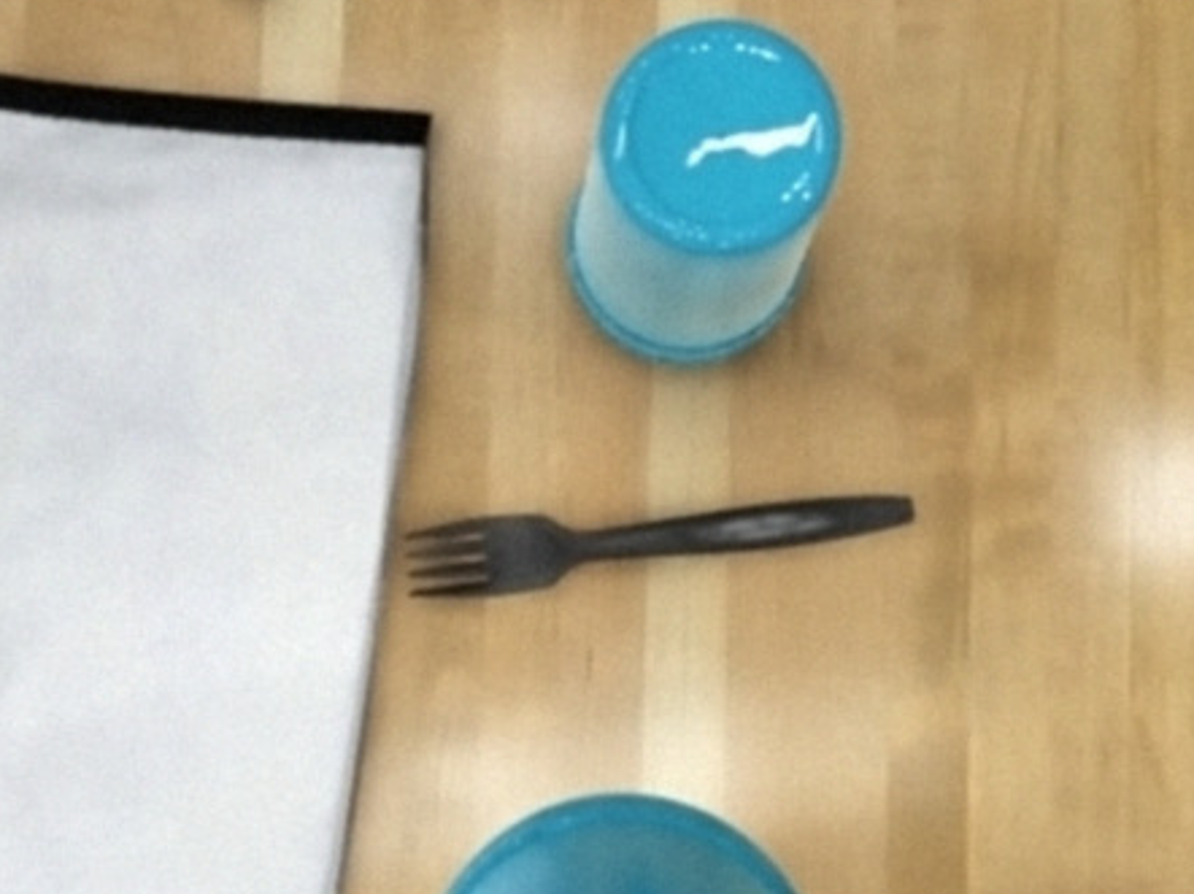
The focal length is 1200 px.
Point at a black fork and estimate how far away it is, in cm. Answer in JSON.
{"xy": [536, 546], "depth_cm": 38.9}
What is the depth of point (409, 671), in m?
0.389
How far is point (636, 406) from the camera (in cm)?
39.3
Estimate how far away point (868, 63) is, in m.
0.397
